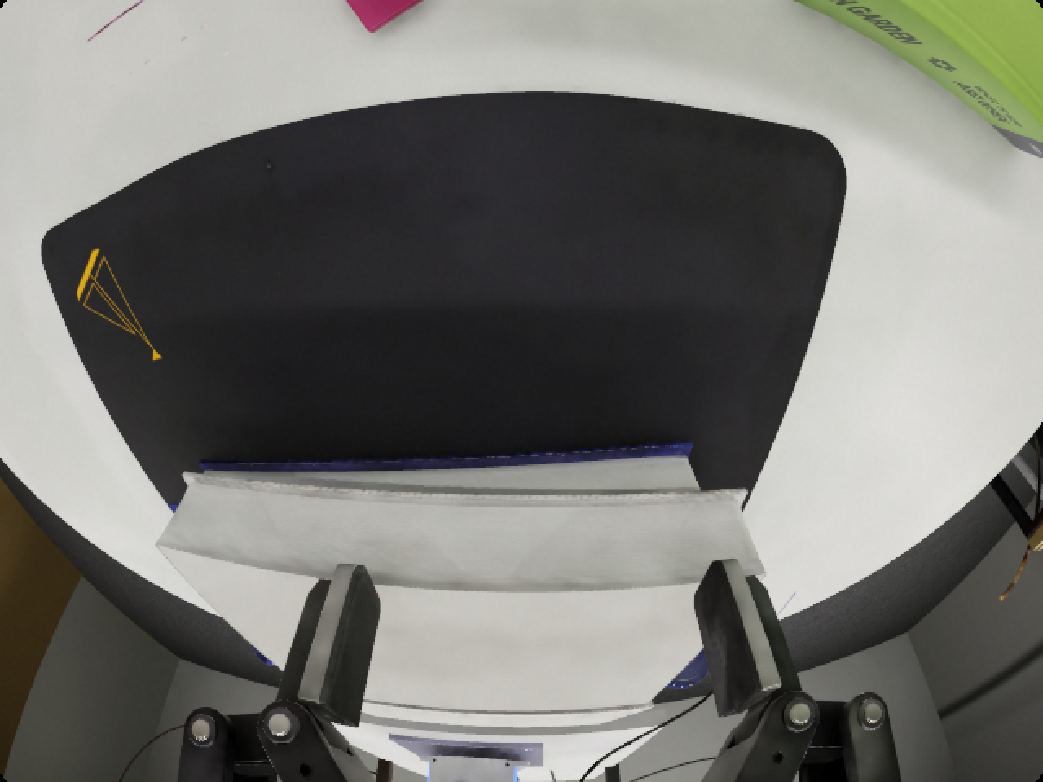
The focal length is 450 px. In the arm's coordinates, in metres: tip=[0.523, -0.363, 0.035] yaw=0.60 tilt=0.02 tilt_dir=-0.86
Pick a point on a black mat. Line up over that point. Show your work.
Black mat: pixel (605, 316)
Where the gripper would land: (533, 385)
Gap right in the image ≈ 0.026 m
Gap up in the image ≈ 0.031 m
Image right, in the arm's axes = (cos(yaw), sin(yaw)) = (cos(0.60), sin(0.60)) = (0.825, 0.565)
Image up, in the arm's axes = (-sin(yaw), cos(yaw)) = (-0.565, 0.825)
Move = gap right × image right + gap up × image up = 0.026 × (0.825, 0.565) + 0.031 × (-0.565, 0.825) = (0.004, 0.040) m
Goal = tip + move = (0.523, -0.363) + (0.004, 0.040) = (0.527, -0.323) m
Length of the move = √(0.004² + 0.040²) = 0.040 m
Lined up already (within 0.02 m)? 0.040 ≥ 0.02, so no
